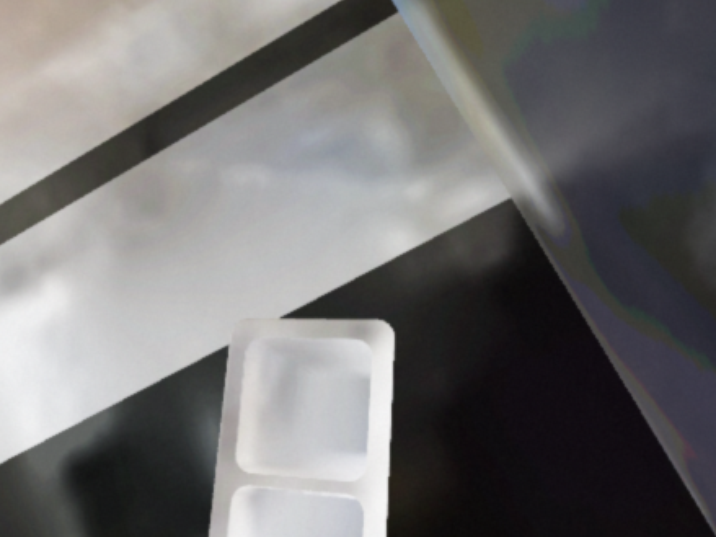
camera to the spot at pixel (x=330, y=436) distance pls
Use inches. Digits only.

8.4

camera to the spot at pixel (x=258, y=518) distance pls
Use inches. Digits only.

6.9

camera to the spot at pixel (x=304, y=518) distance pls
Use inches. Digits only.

7.9

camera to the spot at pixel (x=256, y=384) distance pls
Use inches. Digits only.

7.0

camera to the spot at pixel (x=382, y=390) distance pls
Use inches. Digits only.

6.3

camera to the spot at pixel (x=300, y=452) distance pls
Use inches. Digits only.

7.9

